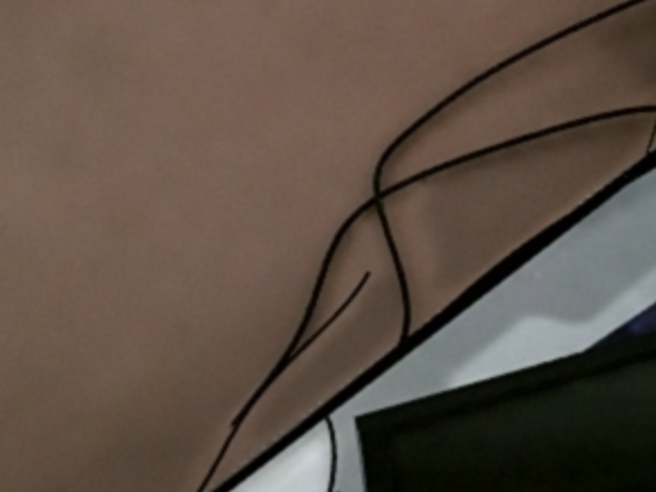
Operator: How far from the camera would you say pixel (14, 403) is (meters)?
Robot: 1.70
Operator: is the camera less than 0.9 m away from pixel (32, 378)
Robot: no
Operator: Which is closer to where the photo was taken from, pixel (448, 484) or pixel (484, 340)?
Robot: pixel (448, 484)
